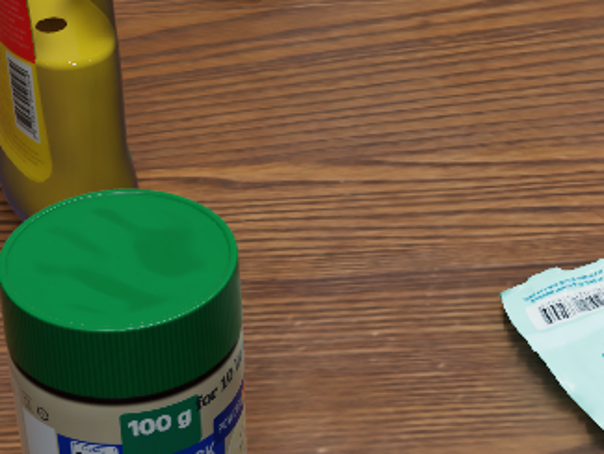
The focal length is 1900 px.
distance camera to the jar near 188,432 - 0.529 metres.
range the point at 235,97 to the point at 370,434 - 0.207 metres.
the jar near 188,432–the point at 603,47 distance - 0.327 metres.
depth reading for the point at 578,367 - 0.603 metres.
